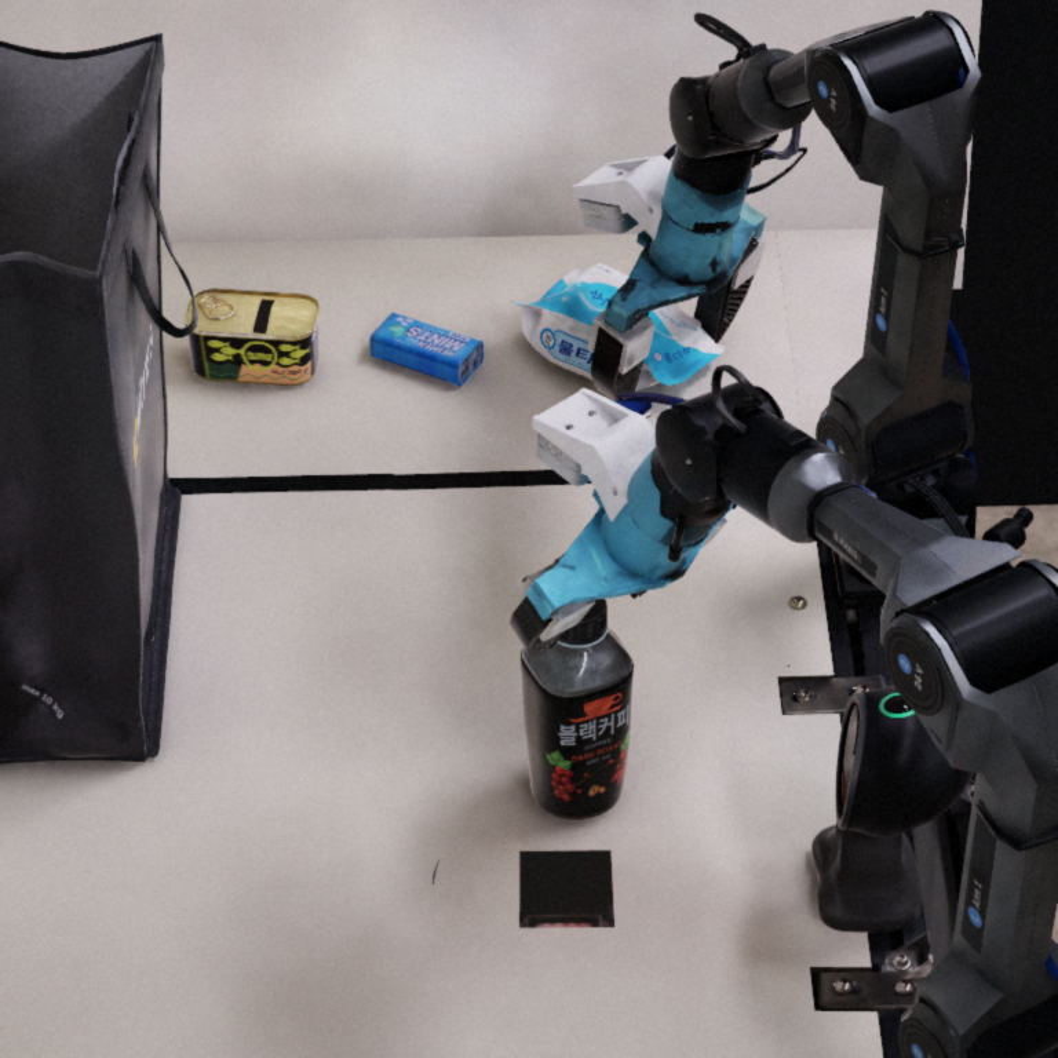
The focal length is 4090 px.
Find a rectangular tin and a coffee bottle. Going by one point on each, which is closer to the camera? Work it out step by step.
Rectangular tin: pixel (233, 345), depth ≈ 306.5 cm
Coffee bottle: pixel (562, 766), depth ≈ 268.0 cm
Compare the depths: 268.0 < 306.5
Closer: coffee bottle
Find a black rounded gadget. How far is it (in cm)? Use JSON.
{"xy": [880, 896], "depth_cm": 263.6}
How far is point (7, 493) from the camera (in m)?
2.64
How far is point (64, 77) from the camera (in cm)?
271.8
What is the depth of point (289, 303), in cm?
309.0
